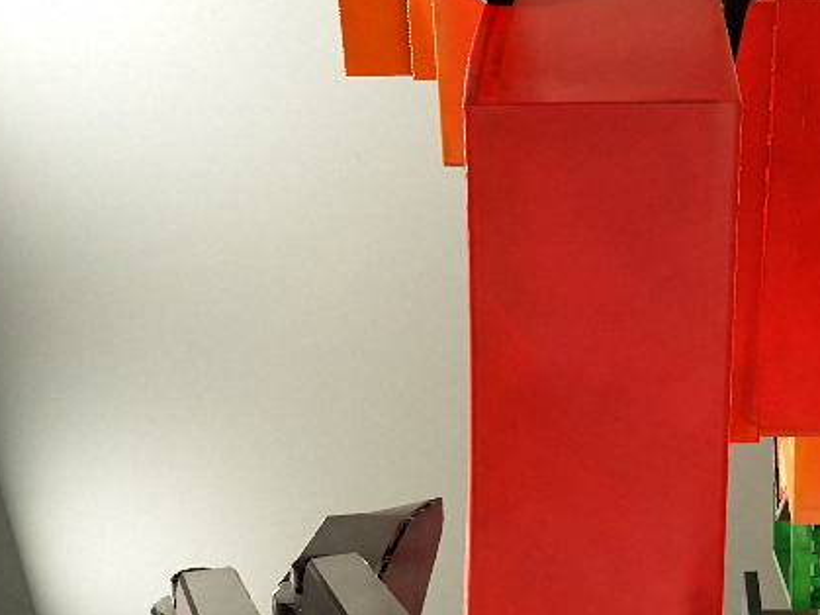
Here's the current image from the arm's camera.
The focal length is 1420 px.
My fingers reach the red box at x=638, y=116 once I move 1 cm to the left, 6 cm up and 1 cm forward.
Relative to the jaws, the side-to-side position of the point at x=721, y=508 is 1 cm to the right.
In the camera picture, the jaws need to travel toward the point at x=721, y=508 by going down.
